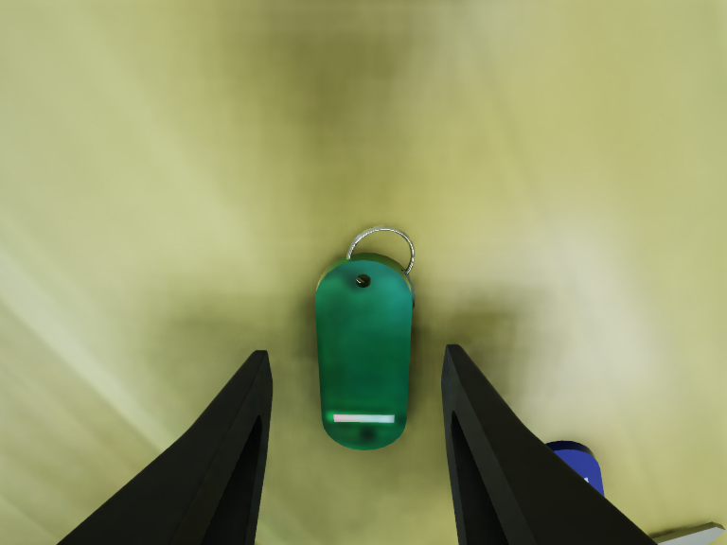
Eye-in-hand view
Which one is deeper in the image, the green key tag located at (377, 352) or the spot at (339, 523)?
spot at (339, 523)
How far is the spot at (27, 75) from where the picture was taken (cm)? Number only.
9.9
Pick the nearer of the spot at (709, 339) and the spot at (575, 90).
spot at (575, 90)
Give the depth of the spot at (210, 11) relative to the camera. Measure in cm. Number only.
9.3
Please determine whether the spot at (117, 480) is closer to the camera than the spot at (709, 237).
Nope.
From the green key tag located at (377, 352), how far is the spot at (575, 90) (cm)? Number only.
7.2
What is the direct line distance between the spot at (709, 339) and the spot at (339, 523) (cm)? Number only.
12.2
